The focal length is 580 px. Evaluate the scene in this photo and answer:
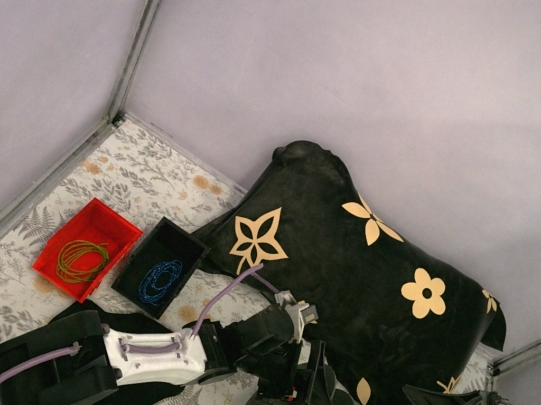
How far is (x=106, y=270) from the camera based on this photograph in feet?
3.553

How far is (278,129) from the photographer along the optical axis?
1323 mm

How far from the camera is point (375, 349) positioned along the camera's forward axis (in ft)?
3.971

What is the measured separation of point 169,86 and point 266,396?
0.768 meters

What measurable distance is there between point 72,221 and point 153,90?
423 millimetres

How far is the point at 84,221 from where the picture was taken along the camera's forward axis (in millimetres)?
1170

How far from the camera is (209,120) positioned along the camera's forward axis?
1.381m

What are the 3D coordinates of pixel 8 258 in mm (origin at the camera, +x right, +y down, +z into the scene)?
(-496, 105, 1095)

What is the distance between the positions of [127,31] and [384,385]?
3.046 feet

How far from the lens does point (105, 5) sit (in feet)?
3.401

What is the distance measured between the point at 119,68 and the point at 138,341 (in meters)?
0.832

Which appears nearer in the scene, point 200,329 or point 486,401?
point 200,329

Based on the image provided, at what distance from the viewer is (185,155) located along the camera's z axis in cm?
146.7

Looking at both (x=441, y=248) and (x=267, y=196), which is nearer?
(x=267, y=196)

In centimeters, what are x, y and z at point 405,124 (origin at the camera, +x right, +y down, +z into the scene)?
(27.8, -16.0, 119.4)

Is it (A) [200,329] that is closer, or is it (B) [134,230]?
(A) [200,329]

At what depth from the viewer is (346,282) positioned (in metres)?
1.193
